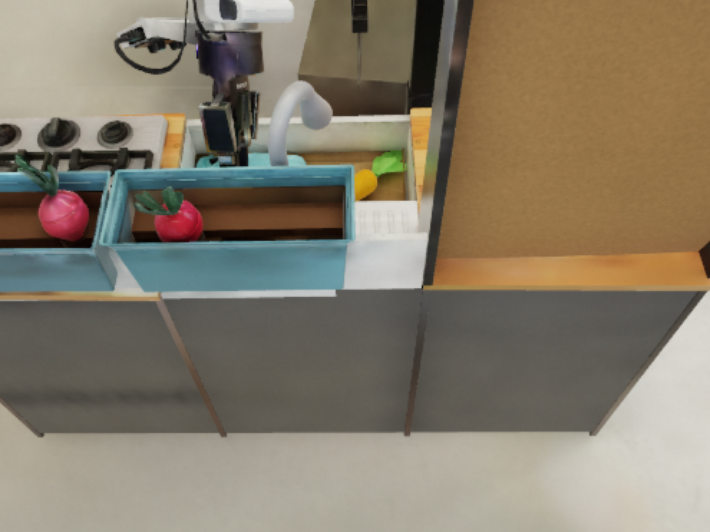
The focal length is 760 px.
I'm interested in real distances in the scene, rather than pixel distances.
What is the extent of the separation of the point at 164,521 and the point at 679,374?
3.237 ft

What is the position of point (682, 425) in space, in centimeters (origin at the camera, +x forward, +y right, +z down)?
(143.4, 59.3, 28.7)

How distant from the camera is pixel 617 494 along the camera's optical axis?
137.2 cm

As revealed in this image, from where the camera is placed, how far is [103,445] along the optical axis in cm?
141.3

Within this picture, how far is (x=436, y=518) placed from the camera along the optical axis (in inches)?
53.16

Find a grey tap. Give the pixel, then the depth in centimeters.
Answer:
(296, 93), 80.2 centimeters

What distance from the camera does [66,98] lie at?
185.7 centimetres

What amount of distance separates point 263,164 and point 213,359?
29.7 cm

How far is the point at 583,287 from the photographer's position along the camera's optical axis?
0.930m

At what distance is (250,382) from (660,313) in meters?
0.602

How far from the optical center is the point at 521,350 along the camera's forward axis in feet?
3.607

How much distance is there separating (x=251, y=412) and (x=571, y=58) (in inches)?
34.15

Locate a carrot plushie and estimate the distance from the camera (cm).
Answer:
[386,162], 111.1 cm

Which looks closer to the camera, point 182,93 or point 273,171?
point 273,171

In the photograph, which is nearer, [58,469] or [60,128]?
[60,128]

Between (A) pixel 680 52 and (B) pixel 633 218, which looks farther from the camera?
(B) pixel 633 218

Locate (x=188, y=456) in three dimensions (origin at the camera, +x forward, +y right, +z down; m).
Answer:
(1.403, -0.306, 0.349)

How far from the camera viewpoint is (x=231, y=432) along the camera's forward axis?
1402 millimetres

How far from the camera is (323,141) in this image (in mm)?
1113

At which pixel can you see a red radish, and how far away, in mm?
[168, 220], 782 mm
